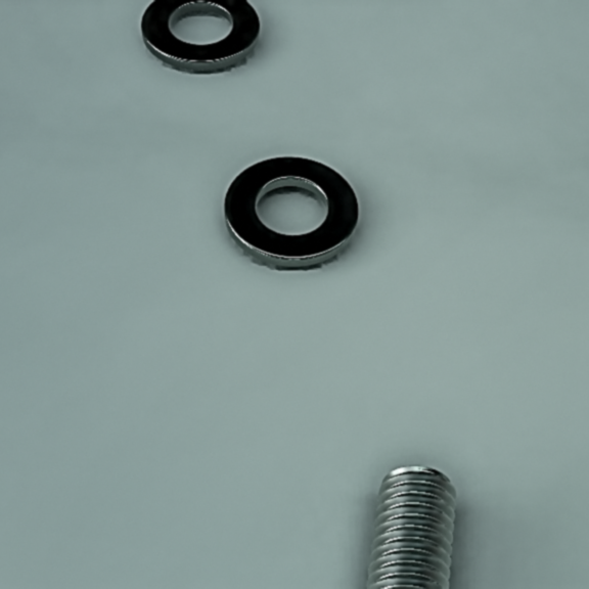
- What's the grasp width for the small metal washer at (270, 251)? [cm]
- About 2.0 cm.
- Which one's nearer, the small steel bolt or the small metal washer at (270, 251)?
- The small steel bolt.
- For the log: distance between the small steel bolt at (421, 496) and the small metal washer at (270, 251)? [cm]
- About 4.6 cm.
